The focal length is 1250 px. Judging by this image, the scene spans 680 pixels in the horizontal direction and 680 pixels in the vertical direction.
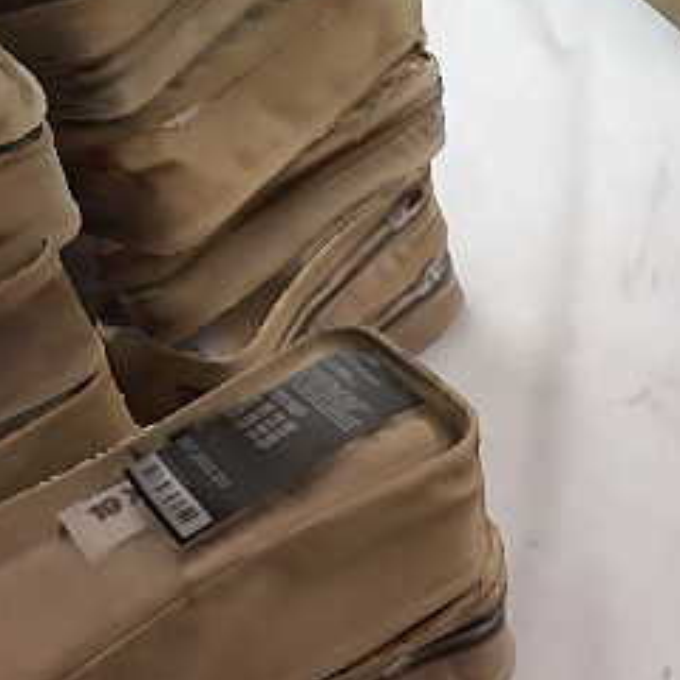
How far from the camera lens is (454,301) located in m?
0.633

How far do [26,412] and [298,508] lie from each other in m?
0.110

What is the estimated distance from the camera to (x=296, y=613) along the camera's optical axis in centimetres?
34.9

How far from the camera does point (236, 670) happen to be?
1.134 ft

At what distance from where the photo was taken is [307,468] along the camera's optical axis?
14.20 inches

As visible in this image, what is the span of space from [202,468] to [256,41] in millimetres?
190

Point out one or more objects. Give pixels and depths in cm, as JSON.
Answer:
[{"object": "stacked pouch", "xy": [182, 596], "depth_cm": 33.2}]

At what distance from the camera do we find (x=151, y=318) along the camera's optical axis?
49.5 centimetres

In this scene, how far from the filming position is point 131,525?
359 mm

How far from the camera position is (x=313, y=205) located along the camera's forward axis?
20.65 inches

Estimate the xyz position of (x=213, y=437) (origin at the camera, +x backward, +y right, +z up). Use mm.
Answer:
(-377, -38, -30)

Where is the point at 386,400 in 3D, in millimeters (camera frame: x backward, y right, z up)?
(-377, 14, -19)

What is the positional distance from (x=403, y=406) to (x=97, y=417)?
108 millimetres

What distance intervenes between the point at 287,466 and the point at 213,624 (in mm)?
52

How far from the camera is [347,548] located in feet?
1.145
